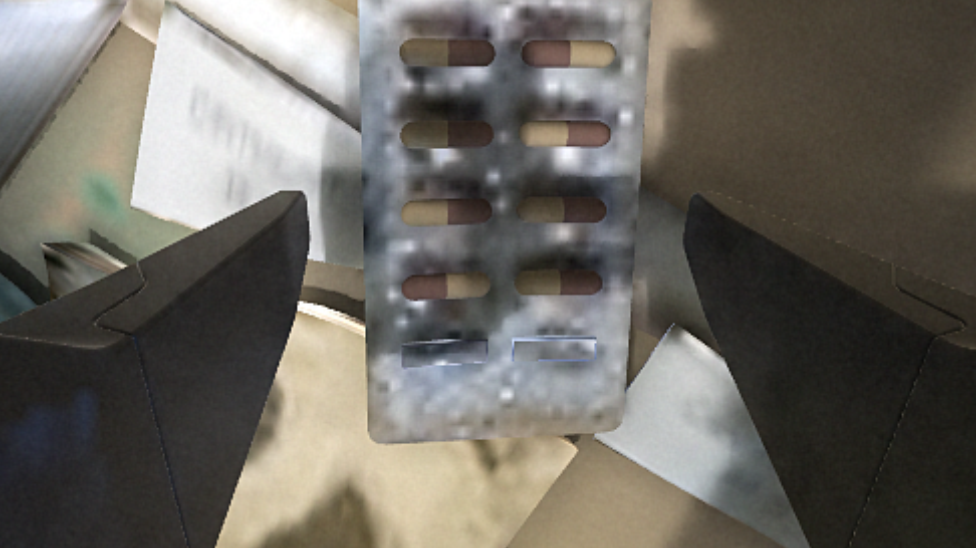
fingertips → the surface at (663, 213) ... 4.9 centimetres
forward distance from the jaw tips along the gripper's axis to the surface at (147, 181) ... 6.6 centimetres
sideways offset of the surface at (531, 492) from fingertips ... right 1.1 centimetres
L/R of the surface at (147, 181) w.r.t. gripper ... left
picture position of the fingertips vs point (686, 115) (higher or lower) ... lower
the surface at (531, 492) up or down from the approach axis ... down
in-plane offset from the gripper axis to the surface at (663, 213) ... right 3.8 centimetres; down 1.4 centimetres
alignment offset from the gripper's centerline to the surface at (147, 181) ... left 9.3 centimetres; down 2.4 centimetres
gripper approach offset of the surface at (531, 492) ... 1.0 centimetres
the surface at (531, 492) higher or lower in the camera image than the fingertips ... lower
